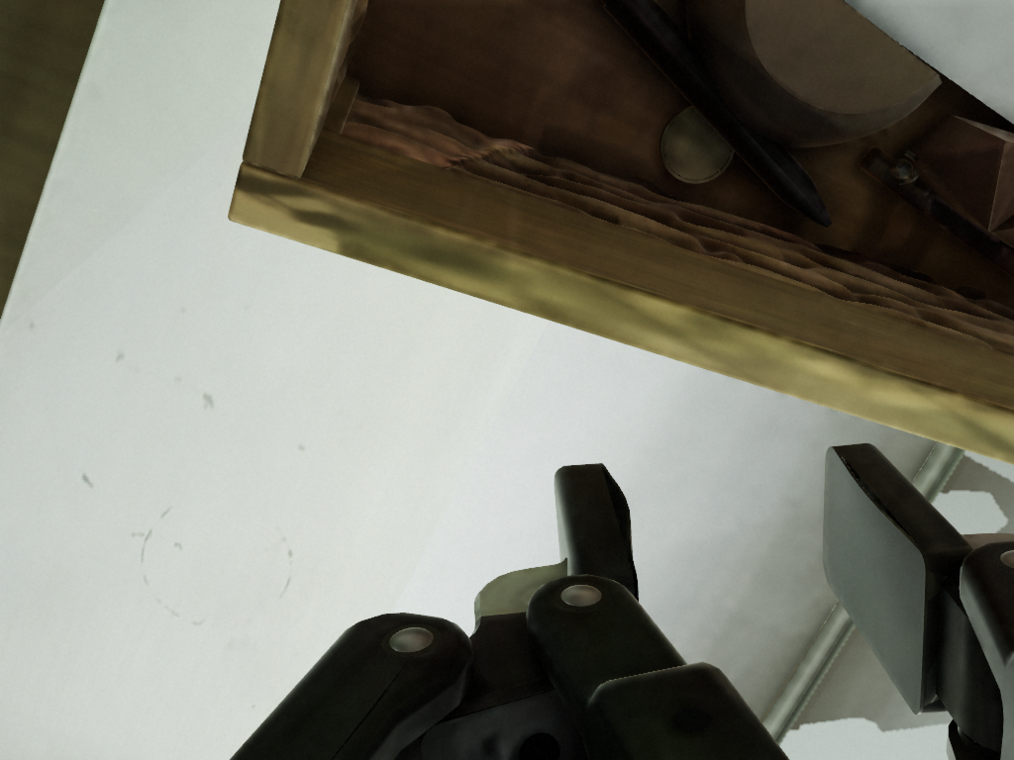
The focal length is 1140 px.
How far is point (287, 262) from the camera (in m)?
0.528
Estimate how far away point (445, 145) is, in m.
0.264
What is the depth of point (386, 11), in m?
0.286
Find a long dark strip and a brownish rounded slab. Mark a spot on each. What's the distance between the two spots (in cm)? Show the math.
Long dark strip: pixel (643, 30), depth ≈ 28.1 cm
Brownish rounded slab: pixel (788, 66), depth ≈ 27.2 cm
Difference across the image ≈ 3.5 cm
Depth difference = 28.1 - 27.2 = 0.9 cm
Total distance = √(difference across the image² + depth difference²) = √(3.5² + 0.9²) = 3.6 cm
